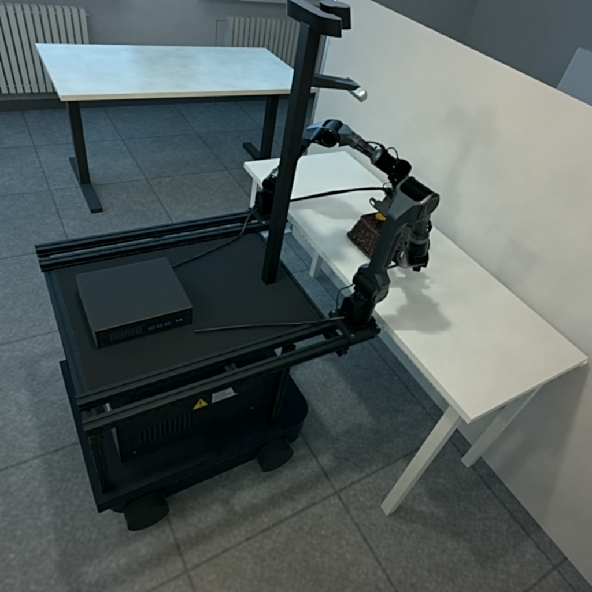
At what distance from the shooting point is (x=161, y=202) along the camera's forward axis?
3018mm

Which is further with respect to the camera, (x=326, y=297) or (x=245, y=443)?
(x=326, y=297)

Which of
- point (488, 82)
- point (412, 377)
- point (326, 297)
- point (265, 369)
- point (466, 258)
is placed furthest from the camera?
point (326, 297)

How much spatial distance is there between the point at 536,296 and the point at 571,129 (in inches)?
21.66

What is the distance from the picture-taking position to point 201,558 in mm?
1552

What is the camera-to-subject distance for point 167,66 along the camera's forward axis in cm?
278.0

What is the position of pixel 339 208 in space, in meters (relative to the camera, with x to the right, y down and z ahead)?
(0.177, -0.353, 1.882)

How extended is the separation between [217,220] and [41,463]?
42.91 inches

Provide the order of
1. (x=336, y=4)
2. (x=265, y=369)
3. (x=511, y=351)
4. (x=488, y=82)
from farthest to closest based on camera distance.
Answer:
(x=488, y=82)
(x=511, y=351)
(x=265, y=369)
(x=336, y=4)

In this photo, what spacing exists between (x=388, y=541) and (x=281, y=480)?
0.445m

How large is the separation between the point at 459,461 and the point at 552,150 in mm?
1285

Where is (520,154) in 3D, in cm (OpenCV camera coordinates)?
(74.7, -47.2, 154.5)

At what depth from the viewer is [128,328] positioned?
1224 millimetres

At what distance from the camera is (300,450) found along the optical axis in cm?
190.1

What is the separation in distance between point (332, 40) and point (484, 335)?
62.78 inches

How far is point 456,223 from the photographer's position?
184.2 centimetres

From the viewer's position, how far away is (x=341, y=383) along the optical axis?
2.188 metres

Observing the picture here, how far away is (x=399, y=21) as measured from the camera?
1.851 metres

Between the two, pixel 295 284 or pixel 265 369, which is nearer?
pixel 265 369

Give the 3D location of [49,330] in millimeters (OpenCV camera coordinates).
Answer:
(-1127, 160, 2123)

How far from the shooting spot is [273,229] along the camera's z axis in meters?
1.371

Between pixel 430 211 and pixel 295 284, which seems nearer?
pixel 430 211

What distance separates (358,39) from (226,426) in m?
1.743
